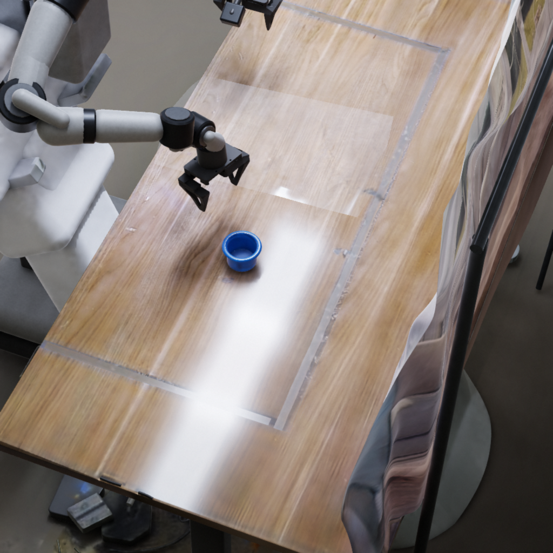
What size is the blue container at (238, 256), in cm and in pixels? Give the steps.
True span: about 8.0 cm
Edges: (232, 269), (247, 231)
Span in pixels = sqrt((247 - 232)^2 + (269 - 231)^2) = 41 px
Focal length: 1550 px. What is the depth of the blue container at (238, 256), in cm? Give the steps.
Depth = focal length * true span / span in pixels = 1550 * 8.0 / 41 = 302.4 cm
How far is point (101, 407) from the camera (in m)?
2.863
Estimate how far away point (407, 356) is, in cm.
218.7
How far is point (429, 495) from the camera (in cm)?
260.8
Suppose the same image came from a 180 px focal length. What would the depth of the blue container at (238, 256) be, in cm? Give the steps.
Depth = focal length * true span / span in pixels = 180 * 8.0 / 41 = 35.1 cm
